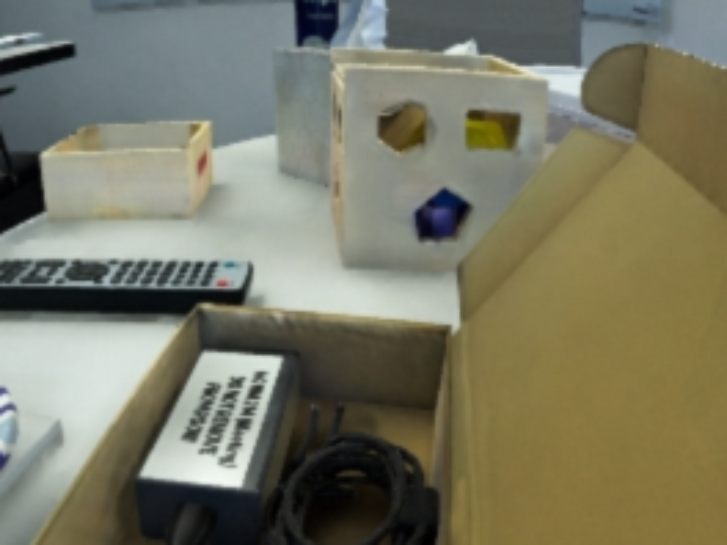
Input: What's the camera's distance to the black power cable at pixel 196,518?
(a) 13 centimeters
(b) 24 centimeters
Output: (b)
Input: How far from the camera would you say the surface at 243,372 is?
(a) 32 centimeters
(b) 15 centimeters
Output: (a)
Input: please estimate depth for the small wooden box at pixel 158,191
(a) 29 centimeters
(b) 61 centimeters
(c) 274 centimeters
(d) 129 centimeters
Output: (b)
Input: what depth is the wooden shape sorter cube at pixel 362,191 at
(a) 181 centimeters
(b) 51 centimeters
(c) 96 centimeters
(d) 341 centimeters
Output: (b)
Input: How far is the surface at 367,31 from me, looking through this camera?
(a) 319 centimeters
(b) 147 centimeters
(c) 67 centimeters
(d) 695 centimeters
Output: (c)
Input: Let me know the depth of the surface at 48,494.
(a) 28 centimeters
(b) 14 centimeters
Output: (a)
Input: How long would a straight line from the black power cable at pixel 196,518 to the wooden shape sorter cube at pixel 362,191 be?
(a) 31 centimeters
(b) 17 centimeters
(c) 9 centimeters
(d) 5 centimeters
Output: (a)
